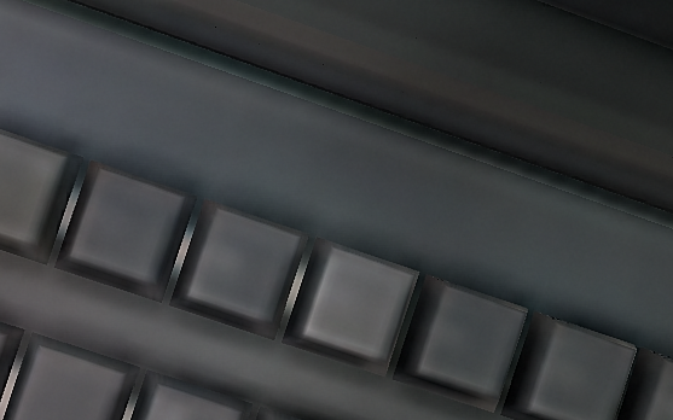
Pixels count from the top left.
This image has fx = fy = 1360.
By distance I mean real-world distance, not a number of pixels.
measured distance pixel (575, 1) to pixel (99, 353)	91 millimetres
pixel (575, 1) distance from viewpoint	211 millimetres
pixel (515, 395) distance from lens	221 millimetres
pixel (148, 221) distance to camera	208 millimetres
